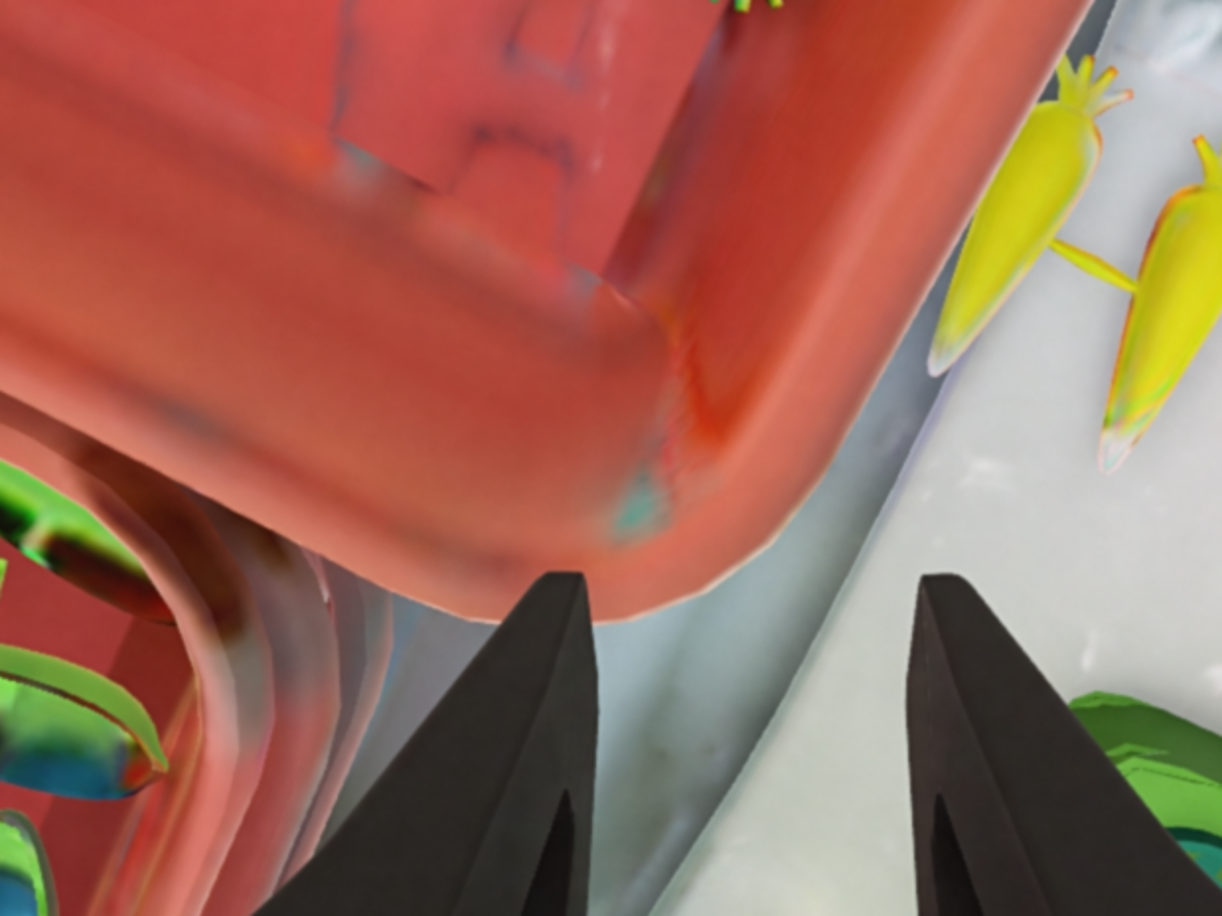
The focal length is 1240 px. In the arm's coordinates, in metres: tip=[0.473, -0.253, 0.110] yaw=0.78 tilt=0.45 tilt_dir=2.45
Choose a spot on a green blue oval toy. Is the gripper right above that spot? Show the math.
Green blue oval toy: pixel (60, 733)
Where the gripper would land: (761, 546)
Gap right in the image ≈ -0.089 m
Gap up in the image ≈ -0.037 m
Image right, in the arm's axes = (cos(yaw), sin(yaw)) = (cos(0.78), sin(0.78)) = (0.711, 0.703)
Image up, in the arm's axes = (-sin(yaw), cos(yaw)) = (-0.703, 0.711)
Move = gap right · image right + gap up · image up = -0.089 · (0.711, 0.703) + (-0.037) · (-0.703, 0.711) = (-0.037, -0.089) m
Target = tip + move = (0.473, -0.253) + (-0.037, -0.089) = (0.436, -0.342) m
Distance to move = √((-0.037)² + (-0.089)²) = 0.096 m
Lined up (within 0.02 m)? 0.096 ≥ 0.02, so no
